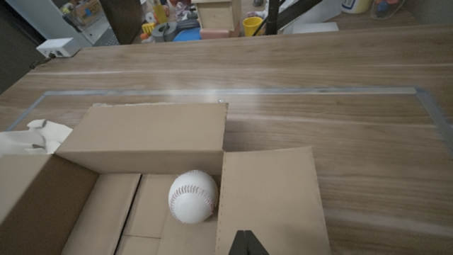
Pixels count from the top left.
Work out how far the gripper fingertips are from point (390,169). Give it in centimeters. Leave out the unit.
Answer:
30.6
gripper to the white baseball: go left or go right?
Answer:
left
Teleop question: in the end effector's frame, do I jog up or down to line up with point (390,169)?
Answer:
down
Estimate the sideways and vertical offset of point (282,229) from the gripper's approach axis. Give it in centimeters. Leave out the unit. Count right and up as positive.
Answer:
[4.2, -3.3]
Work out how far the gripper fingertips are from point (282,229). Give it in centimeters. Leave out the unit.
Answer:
7.1
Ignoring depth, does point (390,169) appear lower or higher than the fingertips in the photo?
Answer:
higher
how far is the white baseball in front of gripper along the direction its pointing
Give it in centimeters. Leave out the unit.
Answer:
10.7
